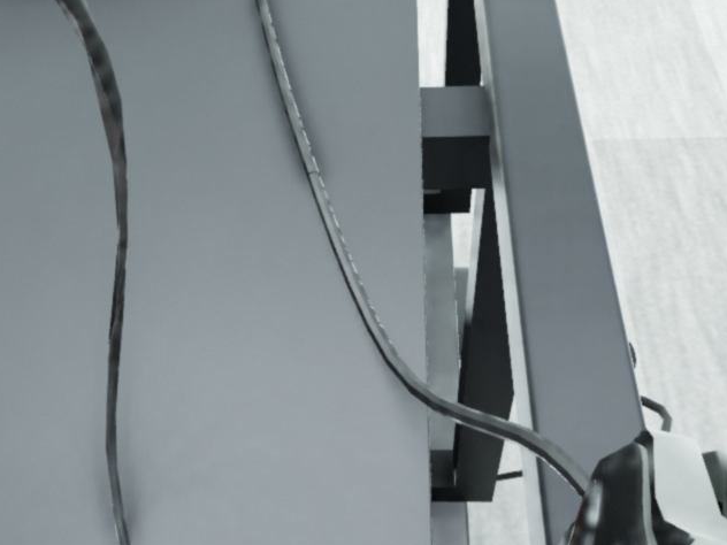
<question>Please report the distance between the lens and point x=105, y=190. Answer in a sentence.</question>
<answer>The camera is 39 centimetres from point x=105, y=190.</answer>
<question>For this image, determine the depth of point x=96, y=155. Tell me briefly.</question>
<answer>Close to 41 centimetres.</answer>
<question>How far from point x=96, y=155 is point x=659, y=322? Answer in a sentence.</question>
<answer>I get 103 centimetres.</answer>
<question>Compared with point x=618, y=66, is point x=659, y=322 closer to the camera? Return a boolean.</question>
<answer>True</answer>
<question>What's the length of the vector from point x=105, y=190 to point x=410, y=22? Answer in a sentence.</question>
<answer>It's about 20 centimetres.</answer>
